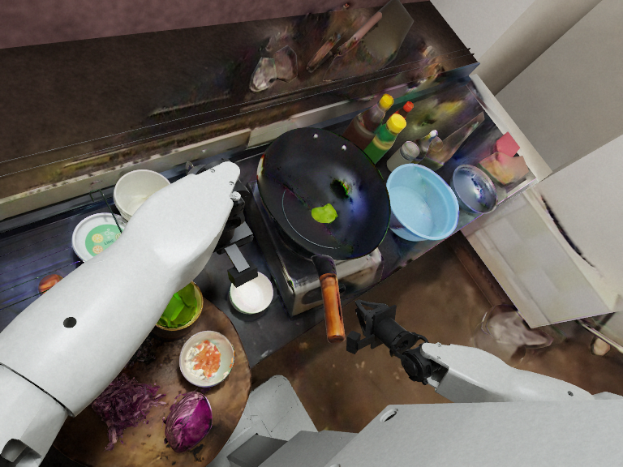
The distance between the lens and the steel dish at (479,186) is 1.5 meters.
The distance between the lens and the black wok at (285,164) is 1.0 meters.
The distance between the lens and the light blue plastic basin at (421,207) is 1.4 meters.
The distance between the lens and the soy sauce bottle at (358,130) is 1.2 meters.
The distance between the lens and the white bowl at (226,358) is 0.8 meters.
